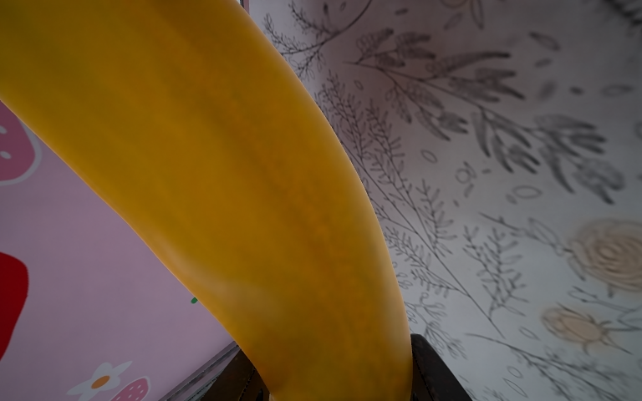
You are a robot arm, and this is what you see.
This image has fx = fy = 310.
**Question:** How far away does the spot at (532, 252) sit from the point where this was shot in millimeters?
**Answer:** 125 mm or so.

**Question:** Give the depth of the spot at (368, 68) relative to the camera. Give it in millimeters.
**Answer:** About 142 mm.

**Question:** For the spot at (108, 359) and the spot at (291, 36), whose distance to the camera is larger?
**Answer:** I'd go with the spot at (108, 359).

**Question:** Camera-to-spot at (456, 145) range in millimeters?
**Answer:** Depth: 128 mm.

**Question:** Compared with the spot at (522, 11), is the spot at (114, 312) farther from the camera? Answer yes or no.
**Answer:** Yes

